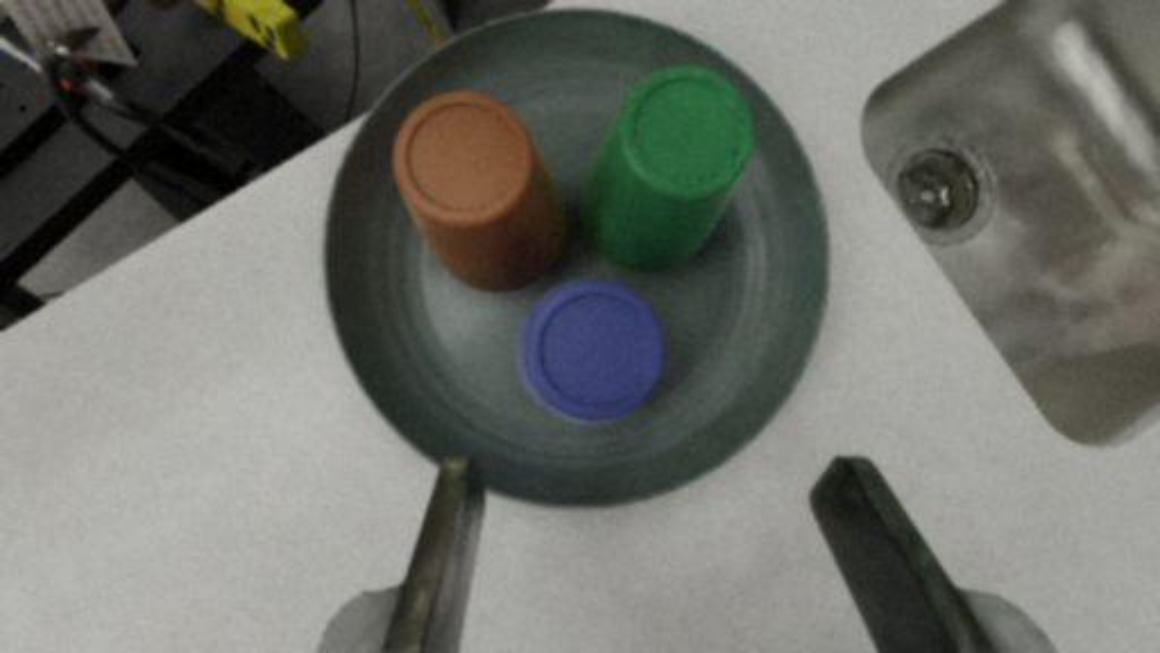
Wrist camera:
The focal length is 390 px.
- grip width for the sink drain at x=936, y=191 (cm): 7.7
- grip width for the orange cup at x=485, y=159 (cm): 5.5
- grip width for the blue cup at x=615, y=350 (cm): 6.0
- grip width for the green cup at x=689, y=171 (cm): 5.7
- the blue cup at x=615, y=350 ↔ the sink drain at x=936, y=191 distance (cm): 49.5
- the green cup at x=689, y=171 len (cm): 9.4
- the orange cup at x=485, y=159 end-to-end length (cm): 9.2
